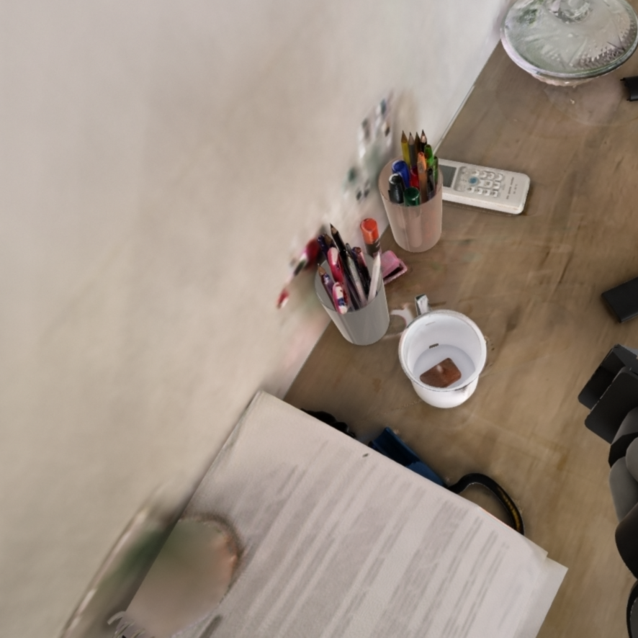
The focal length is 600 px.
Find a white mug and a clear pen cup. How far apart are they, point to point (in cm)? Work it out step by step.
White mug: at (455, 333), depth ≈ 65.6 cm
Clear pen cup: at (422, 237), depth ≈ 72.8 cm
Offset in the image plane ≈ 11.2 cm
Depth offset = 72.8 - 65.6 = 7.2 cm
Total distance = √(offset in the image plane² + depth offset²) = √(11.2² + 7.2²) = 13.3 cm
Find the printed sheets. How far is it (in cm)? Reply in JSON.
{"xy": [533, 613], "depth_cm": 51.0}
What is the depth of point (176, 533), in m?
0.56
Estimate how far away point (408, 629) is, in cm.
50.1
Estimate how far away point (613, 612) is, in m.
0.57
